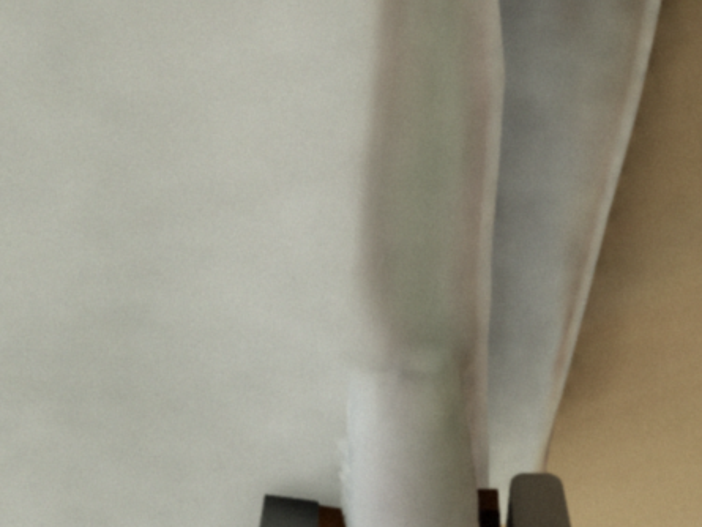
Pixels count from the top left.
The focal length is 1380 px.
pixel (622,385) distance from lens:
20.4cm
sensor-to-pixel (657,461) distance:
21.6cm
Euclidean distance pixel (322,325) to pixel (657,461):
13.6cm
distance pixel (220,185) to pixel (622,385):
12.9cm
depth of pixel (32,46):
8.1cm
